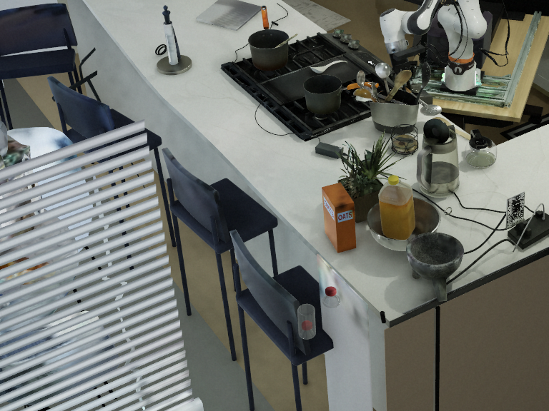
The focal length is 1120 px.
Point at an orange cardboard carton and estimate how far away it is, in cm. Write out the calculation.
Position in the image: (342, 201)
Opposite edges: (336, 183), (342, 251)
Span in pixels = √((342 - 336)² + (251 - 183)²) = 68 px
Physical span ≈ 25.5 cm
Depth = focal length · physical span / span in pixels = 1120 · 25.5 / 68 = 420.0 cm
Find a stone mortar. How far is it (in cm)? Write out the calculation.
Position in the image: (434, 255)
Opposite edges: (406, 253), (453, 271)
Span in pixels = √((453 - 406)² + (271 - 253)²) = 50 px
Physical span ≈ 17.4 cm
Depth = focal length · physical span / span in pixels = 1120 · 17.4 / 50 = 389.8 cm
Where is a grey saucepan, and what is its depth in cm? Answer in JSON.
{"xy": [324, 97], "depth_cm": 480.0}
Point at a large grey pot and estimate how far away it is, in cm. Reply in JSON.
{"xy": [264, 62], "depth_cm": 517.7}
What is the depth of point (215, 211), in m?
4.56
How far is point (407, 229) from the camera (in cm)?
413.7
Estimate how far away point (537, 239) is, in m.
4.10
